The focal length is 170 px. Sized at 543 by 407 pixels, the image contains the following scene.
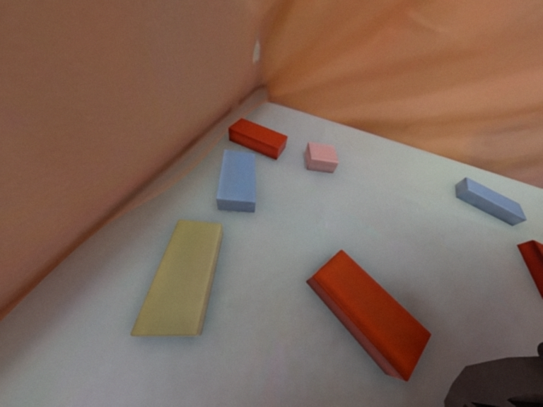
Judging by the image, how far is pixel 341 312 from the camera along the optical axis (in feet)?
0.31

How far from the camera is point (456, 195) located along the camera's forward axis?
0.653 ft

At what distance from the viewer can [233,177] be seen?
13.6 centimetres

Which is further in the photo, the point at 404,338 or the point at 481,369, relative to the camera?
the point at 404,338

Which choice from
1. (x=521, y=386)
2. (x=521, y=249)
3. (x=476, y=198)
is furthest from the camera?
(x=476, y=198)

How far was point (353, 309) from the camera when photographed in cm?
9.3

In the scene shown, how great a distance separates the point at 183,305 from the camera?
0.267 ft

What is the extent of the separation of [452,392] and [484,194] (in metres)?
0.21

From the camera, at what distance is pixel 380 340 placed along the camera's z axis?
0.09 metres

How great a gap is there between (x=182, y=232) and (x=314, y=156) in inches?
5.32

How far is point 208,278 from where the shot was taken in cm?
9.1

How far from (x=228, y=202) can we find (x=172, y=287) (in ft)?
0.20

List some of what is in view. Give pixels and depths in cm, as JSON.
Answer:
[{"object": "blue block", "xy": [242, 199], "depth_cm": 12.4}, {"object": "small pink block", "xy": [328, 161], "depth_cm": 17.3}, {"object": "yellow-tan block", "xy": [175, 280], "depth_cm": 8.7}, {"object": "red block", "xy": [394, 352], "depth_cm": 8.4}]

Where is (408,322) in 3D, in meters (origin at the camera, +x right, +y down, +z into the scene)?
(0.072, 0.063, 0.092)

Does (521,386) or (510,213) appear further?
(510,213)

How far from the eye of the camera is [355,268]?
106 millimetres

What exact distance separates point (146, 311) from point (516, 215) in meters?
0.32

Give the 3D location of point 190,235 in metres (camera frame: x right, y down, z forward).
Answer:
(-0.048, 0.019, 0.102)
